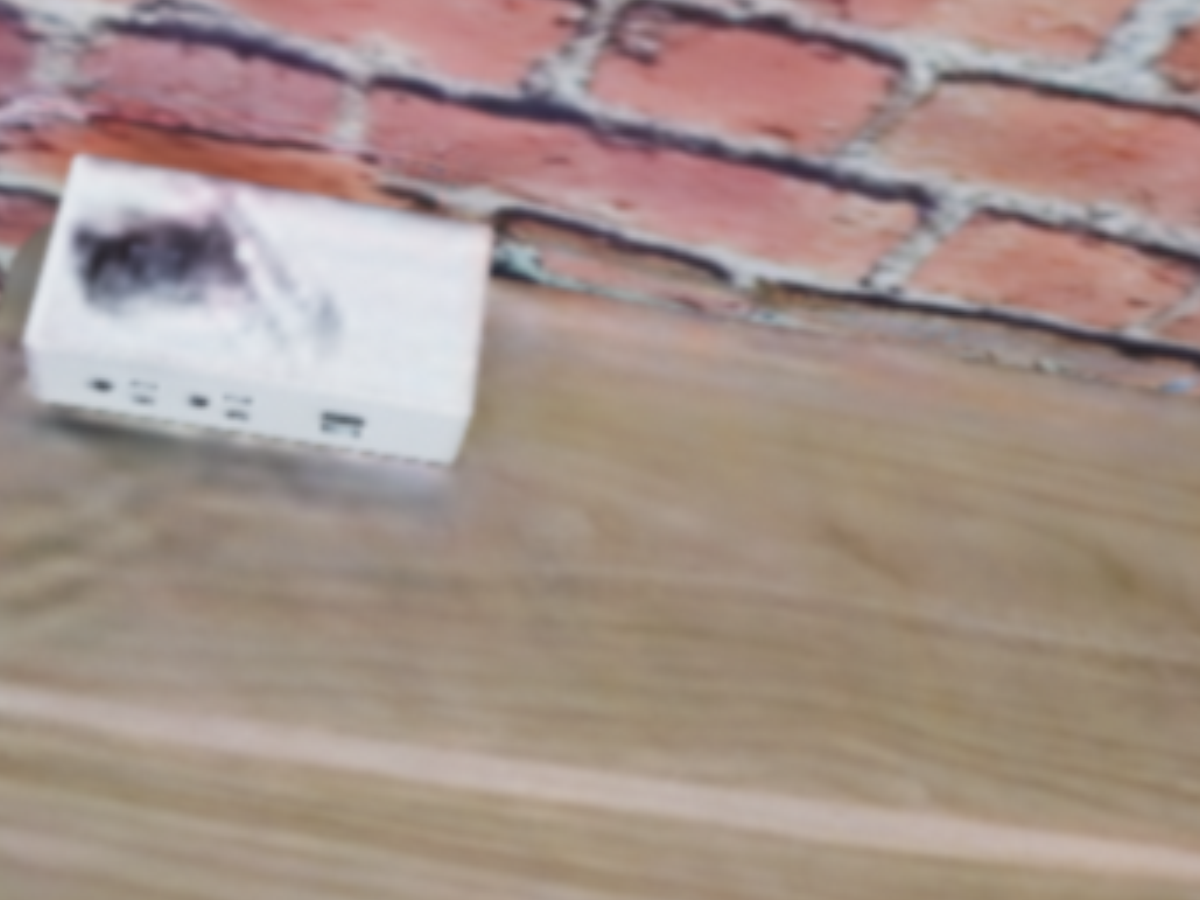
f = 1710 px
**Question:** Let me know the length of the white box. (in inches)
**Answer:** Approximately 5.4 in.

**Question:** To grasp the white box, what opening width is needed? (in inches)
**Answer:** Just about 3.2 in.

